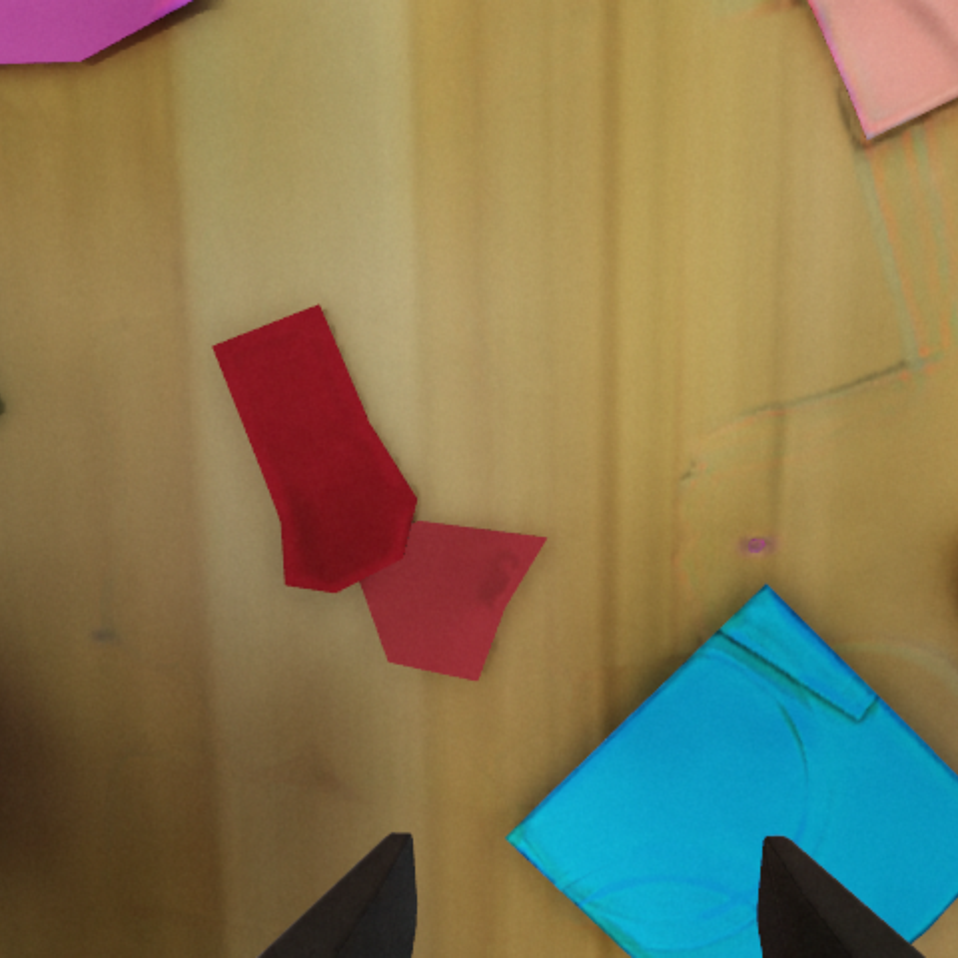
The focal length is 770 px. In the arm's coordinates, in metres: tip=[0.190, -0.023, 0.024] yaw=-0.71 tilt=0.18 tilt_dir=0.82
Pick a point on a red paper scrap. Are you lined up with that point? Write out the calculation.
Red paper scrap: at (440, 577)
Going straight down, the gripper lands at: (578, 647)
Gap right in the image ≈ -0.033 m
Gap up in the image ≈ 0.018 m
Image right, in the arm's axes = (cos(yaw), sin(yaw)) = (cos(-0.71), sin(-0.71)) = (0.758, -0.652)
Image up, in the arm's axes = (-sin(yaw), cos(yaw)) = (0.652, 0.758)
Move = gap right × image right + gap up × image up = -0.033 × (0.758, -0.652) + 0.018 × (0.652, 0.758) = (-0.013, 0.035) m
Target = tip + move = (0.190, -0.023) + (-0.013, 0.035) = (0.177, 0.012) m
Length of the move = √((-0.013)² + 0.035²) = 0.037 m
Lined up (within 0.02 m)? 0.037 ≥ 0.02, so no
